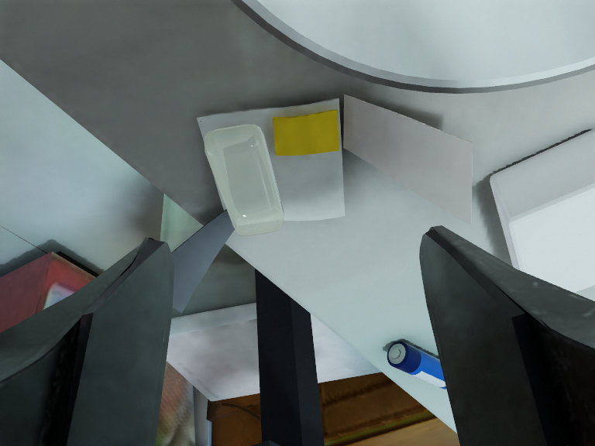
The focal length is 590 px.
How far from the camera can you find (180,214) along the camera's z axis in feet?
2.83

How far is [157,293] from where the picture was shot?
134 mm

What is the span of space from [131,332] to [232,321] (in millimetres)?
613

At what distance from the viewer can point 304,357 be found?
0.59 m

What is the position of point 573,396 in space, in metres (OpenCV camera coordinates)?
(0.035, 0.022, 0.076)

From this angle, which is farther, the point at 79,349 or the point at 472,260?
the point at 472,260

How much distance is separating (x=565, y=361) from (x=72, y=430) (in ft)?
0.22

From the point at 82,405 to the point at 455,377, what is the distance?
2.96 inches

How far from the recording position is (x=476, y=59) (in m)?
0.12

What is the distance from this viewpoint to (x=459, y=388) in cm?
12.2

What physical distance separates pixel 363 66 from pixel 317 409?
503mm

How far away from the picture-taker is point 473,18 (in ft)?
0.40

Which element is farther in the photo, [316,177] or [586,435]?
[316,177]

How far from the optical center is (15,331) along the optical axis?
9.1 centimetres

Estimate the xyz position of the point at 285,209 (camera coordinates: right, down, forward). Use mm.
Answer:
(-4, -5, 222)

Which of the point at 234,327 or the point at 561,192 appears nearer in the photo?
the point at 561,192

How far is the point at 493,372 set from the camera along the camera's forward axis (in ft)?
0.33

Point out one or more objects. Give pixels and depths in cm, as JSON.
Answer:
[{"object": "blue battery", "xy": [431, 366], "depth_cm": 32.2}, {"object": "torn battery packet", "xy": [262, 146], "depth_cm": 18.5}]
